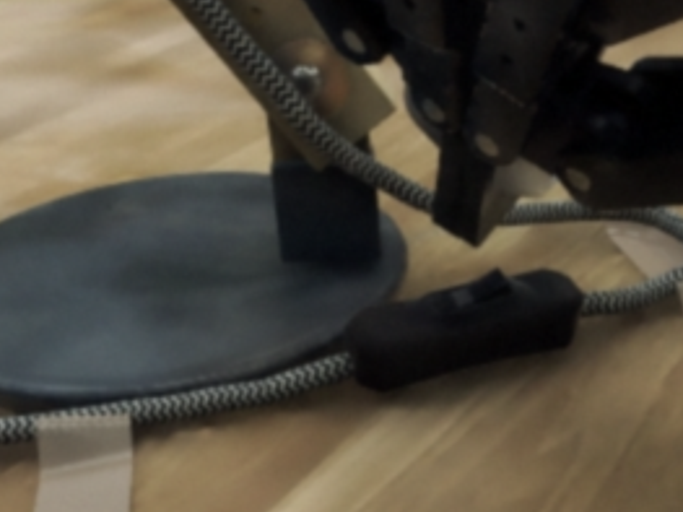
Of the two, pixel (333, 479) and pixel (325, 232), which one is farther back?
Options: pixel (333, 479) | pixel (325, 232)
pixel (325, 232)
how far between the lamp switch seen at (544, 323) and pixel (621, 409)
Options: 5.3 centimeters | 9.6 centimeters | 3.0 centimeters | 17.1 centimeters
3.0 centimeters
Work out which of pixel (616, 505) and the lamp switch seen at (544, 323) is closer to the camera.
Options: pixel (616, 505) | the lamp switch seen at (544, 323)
pixel (616, 505)
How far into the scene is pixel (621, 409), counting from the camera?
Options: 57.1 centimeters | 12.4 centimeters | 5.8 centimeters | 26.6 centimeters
26.6 centimeters
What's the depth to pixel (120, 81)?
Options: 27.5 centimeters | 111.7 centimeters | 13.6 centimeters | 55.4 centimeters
55.4 centimeters
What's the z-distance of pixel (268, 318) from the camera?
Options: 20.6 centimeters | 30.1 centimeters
30.1 centimeters
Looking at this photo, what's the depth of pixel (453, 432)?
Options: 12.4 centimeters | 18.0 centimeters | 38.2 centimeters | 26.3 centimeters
26.3 centimeters
